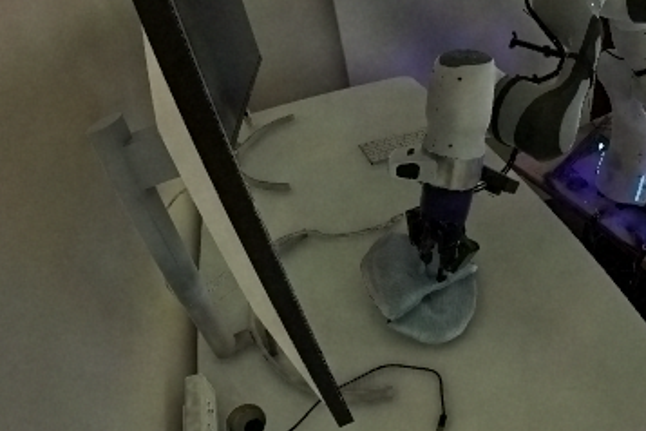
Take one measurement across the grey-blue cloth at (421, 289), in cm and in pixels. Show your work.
Actual size ~ 20.4 cm
Opposite edges: (360, 264), (473, 312)
Size in the image = sqrt((473 - 360)**2 + (312 - 264)**2) = 123 px
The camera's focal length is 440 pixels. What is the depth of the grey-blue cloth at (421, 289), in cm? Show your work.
Depth = focal length * actual size / size in the image = 440 * 20.4 / 123 = 73.0 cm
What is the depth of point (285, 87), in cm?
160.4
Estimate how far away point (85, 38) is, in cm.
56.9
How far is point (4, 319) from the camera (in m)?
0.294
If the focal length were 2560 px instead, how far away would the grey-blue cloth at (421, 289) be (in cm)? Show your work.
Depth = focal length * actual size / size in the image = 2560 * 20.4 / 123 = 424.6 cm
